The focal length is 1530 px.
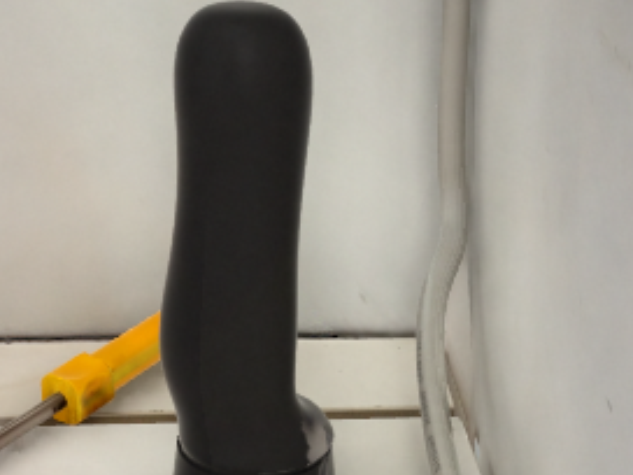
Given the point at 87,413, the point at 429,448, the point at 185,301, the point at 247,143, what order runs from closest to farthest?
the point at 247,143 → the point at 185,301 → the point at 429,448 → the point at 87,413

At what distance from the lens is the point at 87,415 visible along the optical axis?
46.2 centimetres

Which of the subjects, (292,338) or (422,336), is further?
(422,336)

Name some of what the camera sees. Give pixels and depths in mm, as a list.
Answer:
- yellow flat-head screwdriver [108, 366]: 467 mm
- black rounded cylinder [240, 259]: 367 mm

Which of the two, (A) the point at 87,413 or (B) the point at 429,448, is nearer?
(B) the point at 429,448

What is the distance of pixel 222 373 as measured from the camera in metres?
0.380

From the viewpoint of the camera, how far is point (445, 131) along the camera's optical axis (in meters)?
0.466

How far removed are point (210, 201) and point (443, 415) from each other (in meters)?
0.112

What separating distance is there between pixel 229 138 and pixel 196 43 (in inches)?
0.91

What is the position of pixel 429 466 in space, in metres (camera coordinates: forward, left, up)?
(0.428, -0.032, -0.064)

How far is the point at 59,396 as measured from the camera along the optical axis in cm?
45.8

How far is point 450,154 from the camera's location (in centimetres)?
46.6

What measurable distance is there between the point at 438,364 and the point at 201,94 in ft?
0.433

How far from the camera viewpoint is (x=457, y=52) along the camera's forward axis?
461mm

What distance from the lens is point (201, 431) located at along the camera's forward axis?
390mm

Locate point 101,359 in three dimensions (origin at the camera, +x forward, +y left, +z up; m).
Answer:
(0.467, 0.066, -0.037)

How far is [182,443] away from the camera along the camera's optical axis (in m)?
0.400

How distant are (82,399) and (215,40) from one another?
0.492 feet
